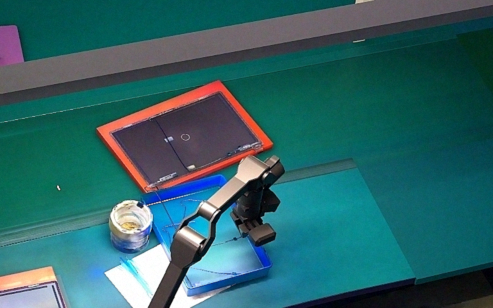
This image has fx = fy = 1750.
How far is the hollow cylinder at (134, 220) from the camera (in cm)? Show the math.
True size ≈ 11.2 cm
Opposite edges: (109, 220), (152, 220)
Size in pixels = 152 - 109 = 43 px
Distance from the camera = focal length * true size / size in pixels = 1750 * 11.2 / 43 = 455.8 cm
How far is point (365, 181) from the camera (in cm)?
480.7
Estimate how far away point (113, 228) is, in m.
4.494
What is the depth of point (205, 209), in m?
4.145
